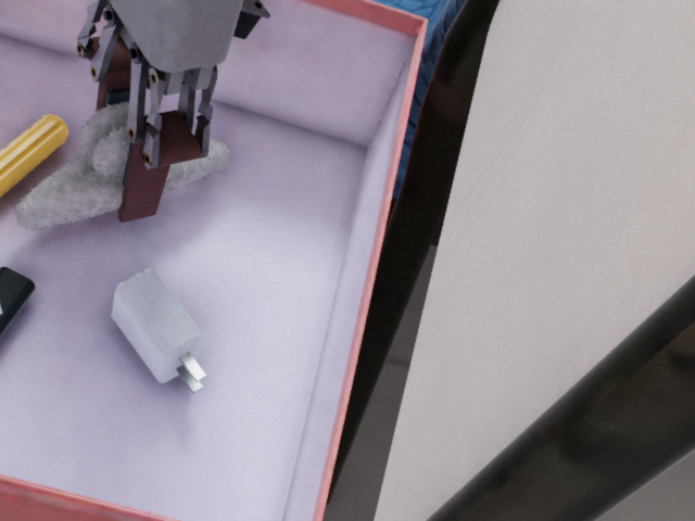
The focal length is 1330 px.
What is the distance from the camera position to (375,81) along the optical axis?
2.459 ft

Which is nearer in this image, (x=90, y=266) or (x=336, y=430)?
(x=336, y=430)

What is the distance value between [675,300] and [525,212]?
17.9 centimetres

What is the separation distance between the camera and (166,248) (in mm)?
731

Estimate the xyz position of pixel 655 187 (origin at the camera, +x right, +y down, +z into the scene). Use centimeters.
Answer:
(7.6, -1.8, 32.7)

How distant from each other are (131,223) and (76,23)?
0.400ft

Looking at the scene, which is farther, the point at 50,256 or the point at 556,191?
the point at 50,256

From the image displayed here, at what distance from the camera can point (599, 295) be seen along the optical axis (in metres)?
0.337

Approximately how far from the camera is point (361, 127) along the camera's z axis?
78.5cm

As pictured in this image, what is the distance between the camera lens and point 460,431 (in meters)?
0.415

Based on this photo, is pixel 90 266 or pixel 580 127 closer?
pixel 580 127

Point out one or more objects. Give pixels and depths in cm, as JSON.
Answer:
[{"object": "black rectangular bar", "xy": [4, 286], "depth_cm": 67.8}, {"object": "small white charger", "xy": [175, 350], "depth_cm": 65.3}, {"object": "yellow handled screwdriver", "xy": [32, 149], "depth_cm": 72.1}]

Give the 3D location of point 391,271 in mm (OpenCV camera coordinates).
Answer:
(28, 7, 838)

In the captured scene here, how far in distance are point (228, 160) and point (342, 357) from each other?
16.6cm

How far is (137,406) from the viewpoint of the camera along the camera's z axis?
2.229 ft

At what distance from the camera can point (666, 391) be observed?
0.271 metres

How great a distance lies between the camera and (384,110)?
766 millimetres

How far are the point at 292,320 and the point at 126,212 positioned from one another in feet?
0.352
